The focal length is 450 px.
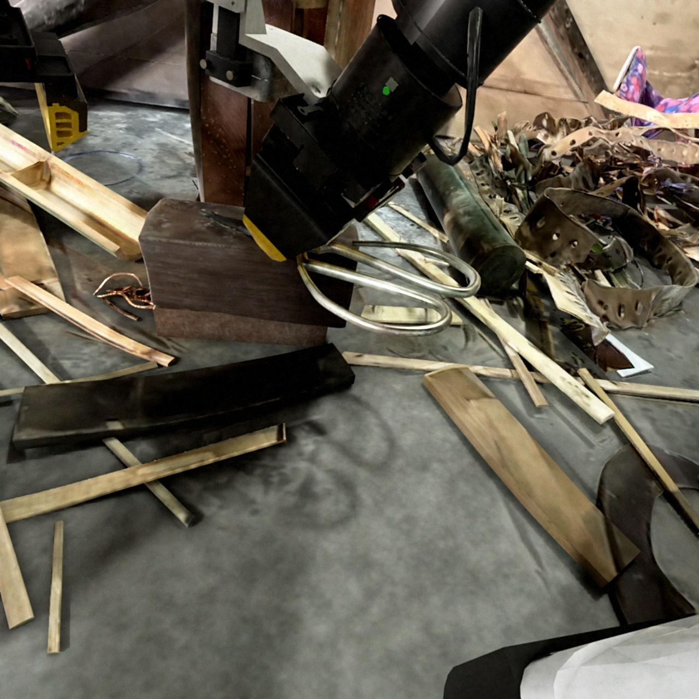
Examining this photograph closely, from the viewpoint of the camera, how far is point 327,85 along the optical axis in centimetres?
24.1

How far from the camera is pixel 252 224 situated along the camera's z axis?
0.265 m

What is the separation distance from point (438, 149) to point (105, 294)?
0.321 meters

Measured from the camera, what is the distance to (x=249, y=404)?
338 mm

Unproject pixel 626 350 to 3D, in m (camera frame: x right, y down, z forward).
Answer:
(0.295, 0.001, 0.479)

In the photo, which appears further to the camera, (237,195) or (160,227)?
(237,195)

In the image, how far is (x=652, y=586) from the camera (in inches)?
11.68

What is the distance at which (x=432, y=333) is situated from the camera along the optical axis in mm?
241

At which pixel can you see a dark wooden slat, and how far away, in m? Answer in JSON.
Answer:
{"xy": [234, 389], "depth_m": 0.342}

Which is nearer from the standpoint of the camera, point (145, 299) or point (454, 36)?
point (454, 36)

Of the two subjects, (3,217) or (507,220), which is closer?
(3,217)

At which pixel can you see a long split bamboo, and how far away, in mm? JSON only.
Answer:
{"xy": [69, 189], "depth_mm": 473}

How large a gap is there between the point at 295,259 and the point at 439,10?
0.155m

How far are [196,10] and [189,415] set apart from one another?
30.6cm

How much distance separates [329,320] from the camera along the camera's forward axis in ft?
1.236

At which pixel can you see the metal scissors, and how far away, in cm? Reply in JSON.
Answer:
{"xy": [426, 284], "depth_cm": 27.8}

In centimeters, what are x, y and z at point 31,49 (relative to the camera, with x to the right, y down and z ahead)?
(-19.6, -18.5, 27.8)

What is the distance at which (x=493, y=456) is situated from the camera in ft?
1.107

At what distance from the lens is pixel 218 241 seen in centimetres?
32.5

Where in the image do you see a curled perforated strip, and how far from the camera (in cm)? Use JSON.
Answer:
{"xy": [551, 224], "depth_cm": 51.0}

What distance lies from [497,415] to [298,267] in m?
0.203

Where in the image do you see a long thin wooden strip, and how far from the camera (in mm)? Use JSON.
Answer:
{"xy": [5, 334], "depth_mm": 348}

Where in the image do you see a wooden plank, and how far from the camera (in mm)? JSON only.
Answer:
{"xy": [469, 400], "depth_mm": 373}
